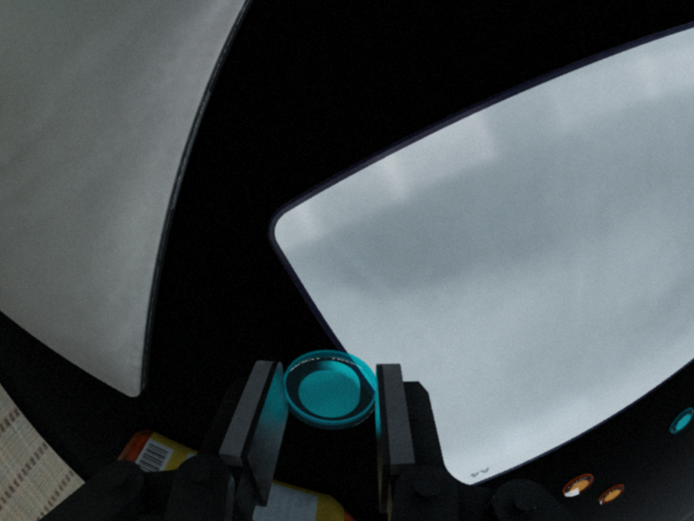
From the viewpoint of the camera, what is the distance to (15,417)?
0.869 feet

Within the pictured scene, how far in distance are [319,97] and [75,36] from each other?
130mm

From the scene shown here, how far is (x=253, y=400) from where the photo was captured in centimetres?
8.2

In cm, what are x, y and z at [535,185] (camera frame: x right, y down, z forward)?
(8.2, -3.3, 13.7)

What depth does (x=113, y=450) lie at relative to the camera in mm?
231

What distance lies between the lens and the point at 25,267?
155 mm

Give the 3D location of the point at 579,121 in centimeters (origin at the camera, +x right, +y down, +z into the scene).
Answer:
(10.2, -6.2, 12.6)

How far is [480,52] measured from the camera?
12.3 cm

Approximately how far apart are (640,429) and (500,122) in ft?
0.88

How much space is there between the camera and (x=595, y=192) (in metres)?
0.14

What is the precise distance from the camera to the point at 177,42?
0.383 ft

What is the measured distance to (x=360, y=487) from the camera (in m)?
0.22

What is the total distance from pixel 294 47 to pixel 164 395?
0.690 feet

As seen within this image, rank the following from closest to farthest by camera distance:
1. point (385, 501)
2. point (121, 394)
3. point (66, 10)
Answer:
point (385, 501) → point (66, 10) → point (121, 394)

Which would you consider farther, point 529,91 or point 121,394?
point 121,394

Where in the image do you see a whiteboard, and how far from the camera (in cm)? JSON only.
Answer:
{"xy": [549, 258], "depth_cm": 14.8}

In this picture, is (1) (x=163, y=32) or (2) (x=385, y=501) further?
(1) (x=163, y=32)

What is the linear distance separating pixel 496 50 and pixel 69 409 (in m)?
0.38
